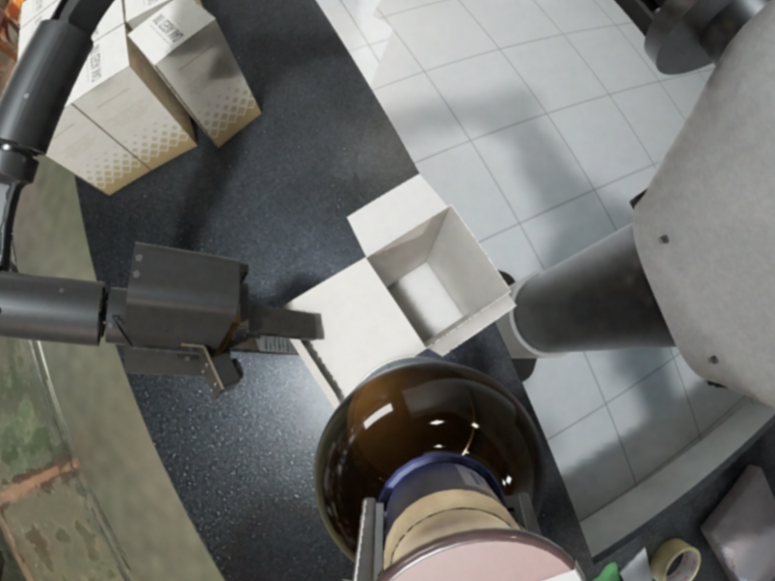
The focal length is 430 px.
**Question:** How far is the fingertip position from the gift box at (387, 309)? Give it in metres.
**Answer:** 0.28 m

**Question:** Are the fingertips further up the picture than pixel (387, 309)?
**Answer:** no

